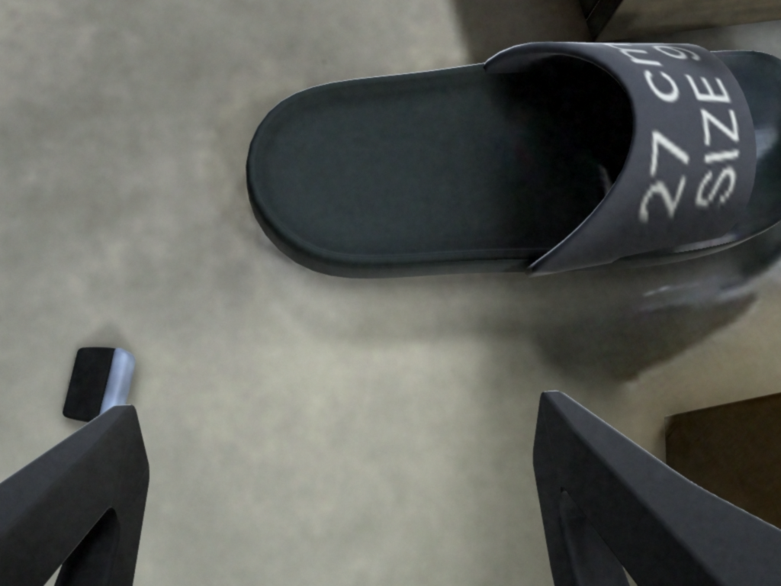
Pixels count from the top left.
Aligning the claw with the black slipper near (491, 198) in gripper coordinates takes 6.1 cm right and 5.7 cm down.
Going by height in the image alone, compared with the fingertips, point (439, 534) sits lower.
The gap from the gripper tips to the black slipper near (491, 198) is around 22.4 cm.
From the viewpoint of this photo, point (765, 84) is 35.6 cm away.
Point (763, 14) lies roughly 37.4 cm from the fingertips.
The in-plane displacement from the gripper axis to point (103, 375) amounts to 9.7 cm left and 10.2 cm down.
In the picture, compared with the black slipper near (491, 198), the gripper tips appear lower.
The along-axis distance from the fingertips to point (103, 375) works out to 14.9 cm.
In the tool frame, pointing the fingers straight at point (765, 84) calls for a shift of 20.0 cm right and 2.5 cm down.
